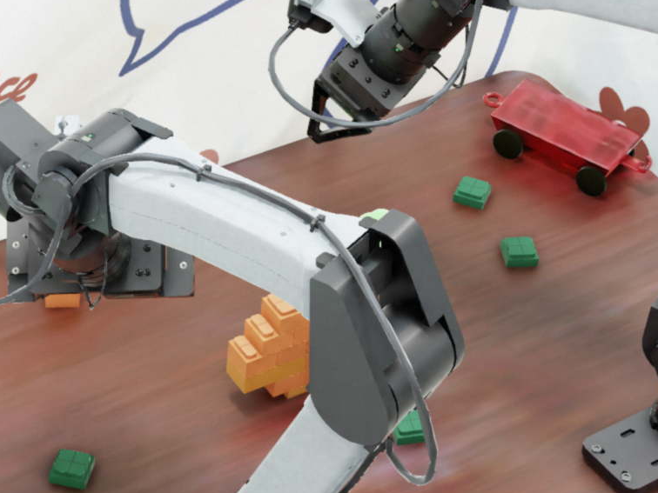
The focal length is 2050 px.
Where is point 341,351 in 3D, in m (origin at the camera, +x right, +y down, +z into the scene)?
(0.008, 0.067, 1.298)

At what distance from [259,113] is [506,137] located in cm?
25.8

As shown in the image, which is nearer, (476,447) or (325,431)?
(325,431)

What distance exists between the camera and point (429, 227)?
2035 millimetres

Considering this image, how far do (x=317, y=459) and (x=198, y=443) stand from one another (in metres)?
0.398

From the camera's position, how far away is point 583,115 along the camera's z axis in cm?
213.1

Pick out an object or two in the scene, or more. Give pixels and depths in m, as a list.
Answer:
- red toy vehicle (574, 134): 2.104 m
- green toy block (67, 473): 1.728 m

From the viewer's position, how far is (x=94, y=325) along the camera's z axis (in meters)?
1.887

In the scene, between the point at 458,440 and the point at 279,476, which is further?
the point at 458,440

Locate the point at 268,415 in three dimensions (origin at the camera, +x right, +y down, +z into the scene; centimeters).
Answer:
(-5.4, 15.0, 181.9)

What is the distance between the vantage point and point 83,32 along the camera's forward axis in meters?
1.815

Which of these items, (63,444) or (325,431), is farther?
(63,444)

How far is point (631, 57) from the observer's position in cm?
216.2

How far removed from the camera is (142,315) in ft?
6.243

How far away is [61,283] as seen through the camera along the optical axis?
1.555 m

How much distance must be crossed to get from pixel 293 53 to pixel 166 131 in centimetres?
64.5

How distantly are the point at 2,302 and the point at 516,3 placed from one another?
0.493 meters

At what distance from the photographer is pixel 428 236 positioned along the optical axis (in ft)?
6.641
